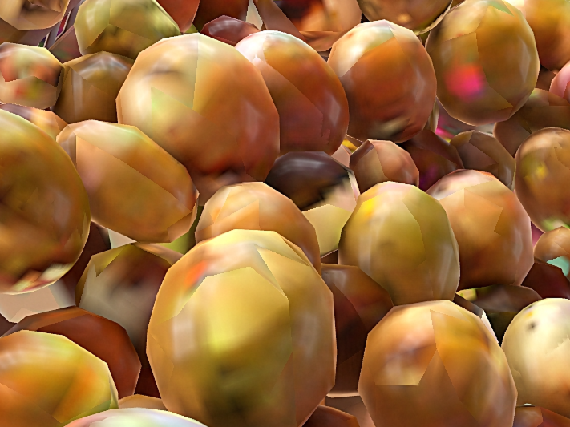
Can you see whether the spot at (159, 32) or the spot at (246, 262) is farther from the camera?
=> The spot at (159, 32).
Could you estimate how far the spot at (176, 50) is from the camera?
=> 31.9cm.
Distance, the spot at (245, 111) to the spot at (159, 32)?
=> 6.5cm.
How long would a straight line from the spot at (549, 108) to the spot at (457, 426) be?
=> 21.7cm.
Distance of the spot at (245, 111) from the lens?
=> 31.9cm.
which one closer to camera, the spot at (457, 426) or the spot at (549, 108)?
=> The spot at (457, 426).
